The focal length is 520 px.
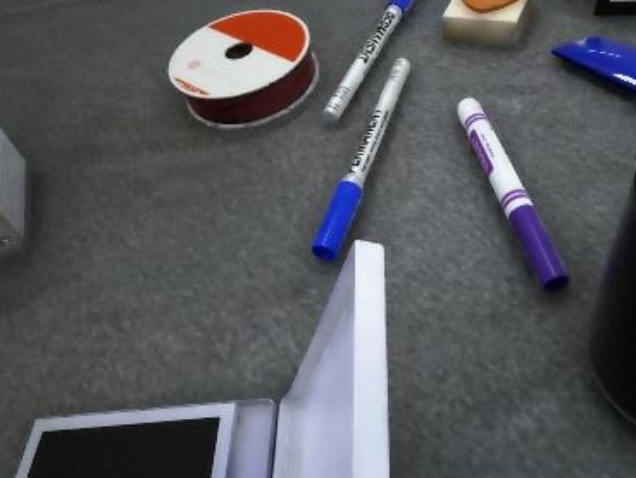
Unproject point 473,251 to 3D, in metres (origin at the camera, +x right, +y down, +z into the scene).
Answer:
(0.081, 0.006, 0.263)

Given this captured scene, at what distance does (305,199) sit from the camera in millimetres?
314

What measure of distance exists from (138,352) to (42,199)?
156 millimetres

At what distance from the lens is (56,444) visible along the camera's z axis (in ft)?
0.80

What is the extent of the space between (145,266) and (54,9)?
1.183ft

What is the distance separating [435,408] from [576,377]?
6.2 centimetres

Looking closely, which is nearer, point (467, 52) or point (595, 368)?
point (595, 368)

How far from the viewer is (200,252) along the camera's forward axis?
30.9cm

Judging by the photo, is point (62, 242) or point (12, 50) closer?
point (62, 242)

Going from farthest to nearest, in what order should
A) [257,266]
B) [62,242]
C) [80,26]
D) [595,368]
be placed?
[80,26]
[62,242]
[257,266]
[595,368]

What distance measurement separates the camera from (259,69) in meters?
0.36

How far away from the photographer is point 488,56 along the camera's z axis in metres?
0.36

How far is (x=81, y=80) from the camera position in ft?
1.51

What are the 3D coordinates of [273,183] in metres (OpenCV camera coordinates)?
(-0.025, -0.032, 0.330)

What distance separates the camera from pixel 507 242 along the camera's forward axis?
26.1 cm

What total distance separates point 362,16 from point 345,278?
1.070 feet

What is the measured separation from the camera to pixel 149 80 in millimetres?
438
